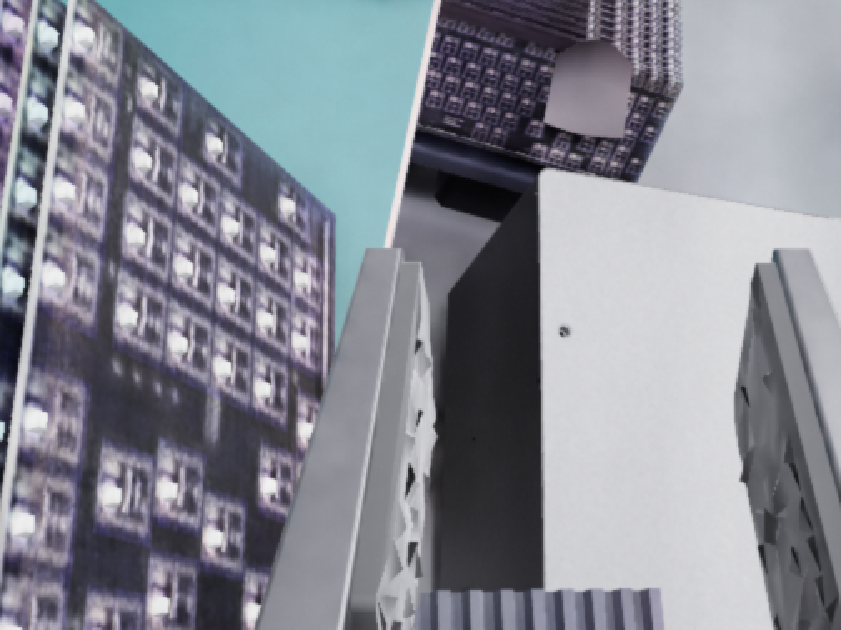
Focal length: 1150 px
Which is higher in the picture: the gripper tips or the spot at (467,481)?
the gripper tips
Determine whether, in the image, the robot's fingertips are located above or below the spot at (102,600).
above
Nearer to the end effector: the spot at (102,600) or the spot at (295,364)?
the spot at (102,600)
